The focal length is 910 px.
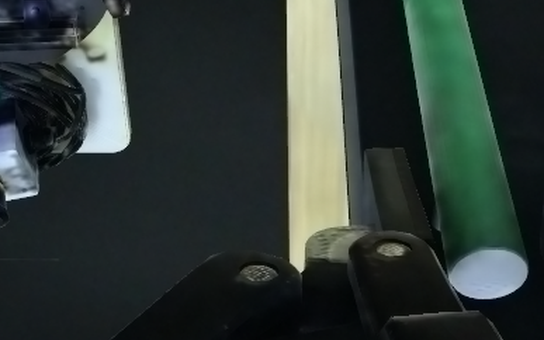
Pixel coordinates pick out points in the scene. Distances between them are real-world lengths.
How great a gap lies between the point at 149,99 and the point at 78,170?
0.263m

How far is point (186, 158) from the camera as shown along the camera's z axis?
1.941 meters

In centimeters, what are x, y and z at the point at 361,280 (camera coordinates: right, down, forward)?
(1.2, 1.4, 11.7)

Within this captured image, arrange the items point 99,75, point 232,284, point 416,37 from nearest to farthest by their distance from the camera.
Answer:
point 232,284 → point 416,37 → point 99,75

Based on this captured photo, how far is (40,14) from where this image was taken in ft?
2.537

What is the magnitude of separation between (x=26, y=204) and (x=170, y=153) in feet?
1.207

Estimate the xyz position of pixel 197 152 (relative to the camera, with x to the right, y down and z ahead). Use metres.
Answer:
(-0.159, -0.037, 1.930)

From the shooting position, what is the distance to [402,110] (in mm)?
224

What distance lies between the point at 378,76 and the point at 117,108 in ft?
2.203

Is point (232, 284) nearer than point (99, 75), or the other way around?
point (232, 284)

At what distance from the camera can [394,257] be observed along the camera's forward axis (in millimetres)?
121

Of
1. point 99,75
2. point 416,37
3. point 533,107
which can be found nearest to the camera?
point 416,37

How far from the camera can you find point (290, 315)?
0.383ft

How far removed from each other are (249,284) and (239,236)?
2.002m

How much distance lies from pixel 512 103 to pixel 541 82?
0.013 meters

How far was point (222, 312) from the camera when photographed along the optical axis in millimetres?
110

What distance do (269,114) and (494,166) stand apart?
1.700m

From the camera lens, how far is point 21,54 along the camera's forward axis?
0.818 metres

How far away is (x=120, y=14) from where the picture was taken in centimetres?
75.5

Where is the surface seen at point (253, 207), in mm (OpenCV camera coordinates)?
(-41, 84, 2045)

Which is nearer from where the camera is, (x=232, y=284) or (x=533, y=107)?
(x=232, y=284)

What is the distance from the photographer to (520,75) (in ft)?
0.780
